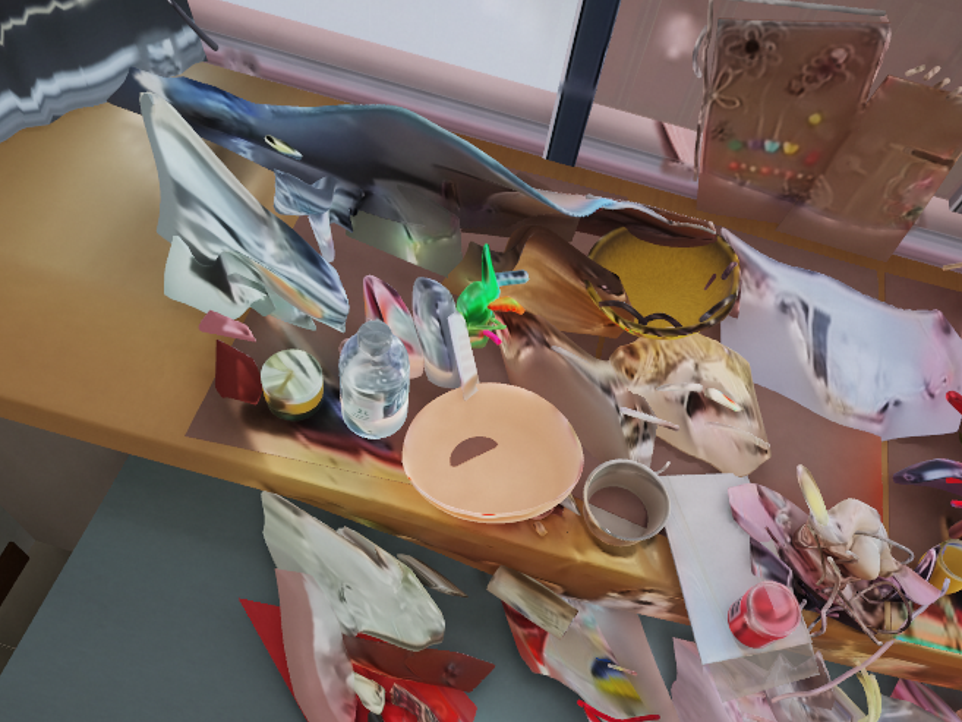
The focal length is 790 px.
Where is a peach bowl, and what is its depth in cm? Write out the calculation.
Location: (546, 470)
Edge pixels: (402, 452), (582, 452)
Size in the image = 582 − 402 = 180 px
Actual size ≈ 20.5 cm
Distance = focal length × actual size / size in the image = 790 × 20.5 / 180 = 90.0 cm
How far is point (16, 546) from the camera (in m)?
1.637
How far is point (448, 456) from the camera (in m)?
0.949
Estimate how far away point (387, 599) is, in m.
0.907
